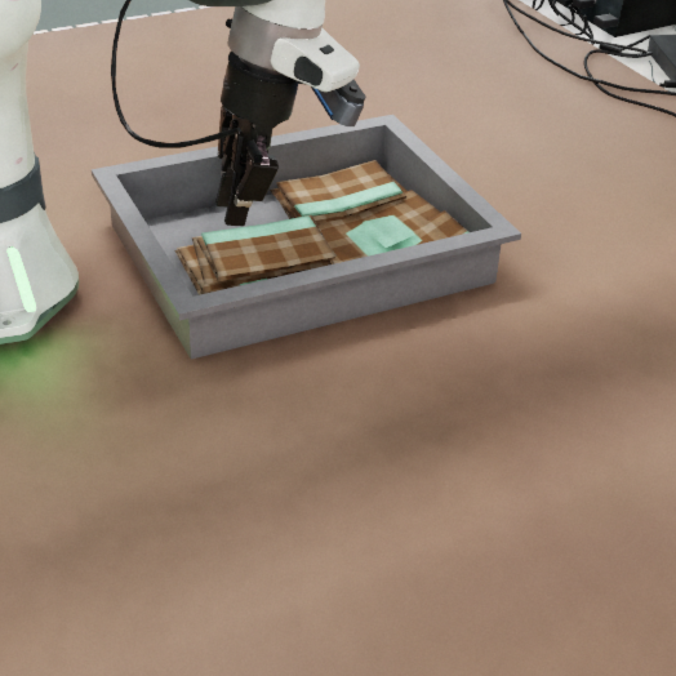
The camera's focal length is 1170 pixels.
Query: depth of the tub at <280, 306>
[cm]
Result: 117.4 cm
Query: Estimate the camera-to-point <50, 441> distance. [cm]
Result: 106.2 cm
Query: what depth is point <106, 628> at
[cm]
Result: 89.7 cm
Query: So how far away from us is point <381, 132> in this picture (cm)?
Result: 143.4 cm
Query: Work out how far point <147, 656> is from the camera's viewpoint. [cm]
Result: 87.8 cm
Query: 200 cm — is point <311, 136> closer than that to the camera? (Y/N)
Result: Y
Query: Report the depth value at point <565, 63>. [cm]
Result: 176.3 cm
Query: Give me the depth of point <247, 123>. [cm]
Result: 120.7 cm
